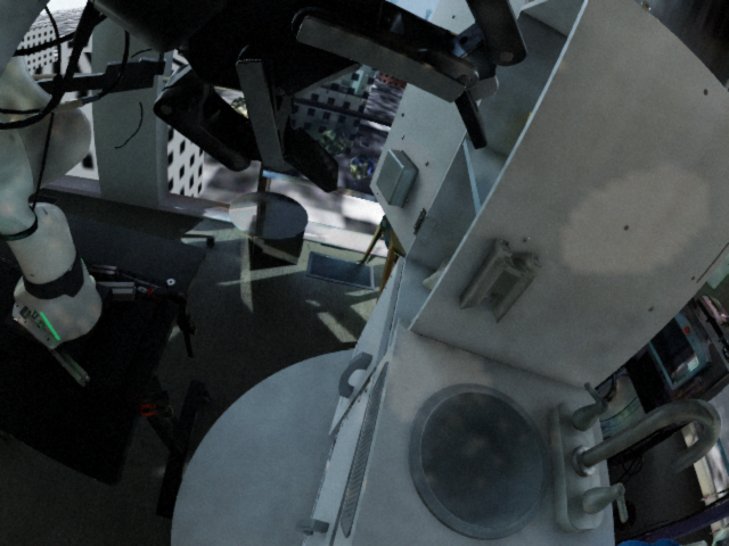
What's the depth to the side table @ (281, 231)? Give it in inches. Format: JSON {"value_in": 67.4}
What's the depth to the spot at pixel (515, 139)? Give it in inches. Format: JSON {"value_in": 17.2}
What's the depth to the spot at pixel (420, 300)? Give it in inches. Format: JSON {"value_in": 21.2}
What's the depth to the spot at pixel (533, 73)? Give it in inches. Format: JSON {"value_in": 14.6}
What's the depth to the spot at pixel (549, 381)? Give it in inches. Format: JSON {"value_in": 14.6}
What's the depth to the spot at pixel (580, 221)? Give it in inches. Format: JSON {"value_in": 9.7}
